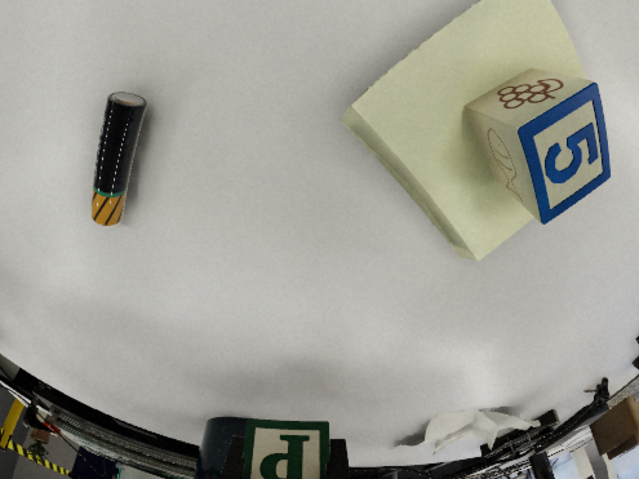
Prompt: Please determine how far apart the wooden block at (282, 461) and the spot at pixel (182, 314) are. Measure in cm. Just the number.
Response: 9.4

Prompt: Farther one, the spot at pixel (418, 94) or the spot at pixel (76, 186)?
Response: spot at pixel (76, 186)

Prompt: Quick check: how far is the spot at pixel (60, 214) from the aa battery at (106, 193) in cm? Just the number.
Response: 5.6

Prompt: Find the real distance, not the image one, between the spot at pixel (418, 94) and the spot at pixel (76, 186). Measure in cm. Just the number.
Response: 13.8

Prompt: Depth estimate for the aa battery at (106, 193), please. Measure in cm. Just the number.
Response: 8.3

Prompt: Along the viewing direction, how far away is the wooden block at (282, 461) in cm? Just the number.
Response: 7.5

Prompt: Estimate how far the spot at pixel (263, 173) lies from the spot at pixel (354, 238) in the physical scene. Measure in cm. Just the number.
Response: 4.2

